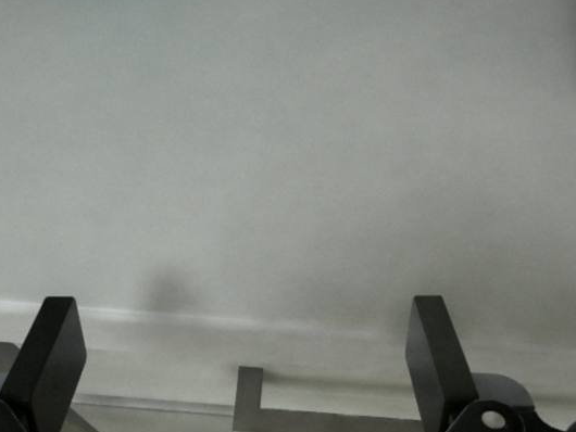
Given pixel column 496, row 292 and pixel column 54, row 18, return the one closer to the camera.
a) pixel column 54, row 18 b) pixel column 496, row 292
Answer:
b)
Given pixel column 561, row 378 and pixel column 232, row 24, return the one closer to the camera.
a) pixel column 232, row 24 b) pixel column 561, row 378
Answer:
b)
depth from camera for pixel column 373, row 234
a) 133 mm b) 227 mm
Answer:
b)
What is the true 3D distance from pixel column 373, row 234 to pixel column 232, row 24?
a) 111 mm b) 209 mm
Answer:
a)
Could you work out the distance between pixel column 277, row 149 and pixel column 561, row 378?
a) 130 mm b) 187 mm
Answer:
a)
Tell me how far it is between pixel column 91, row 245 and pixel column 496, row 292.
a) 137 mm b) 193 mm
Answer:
a)
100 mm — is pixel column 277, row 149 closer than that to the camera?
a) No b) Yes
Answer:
a)
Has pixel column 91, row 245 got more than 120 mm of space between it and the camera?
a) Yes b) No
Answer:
a)
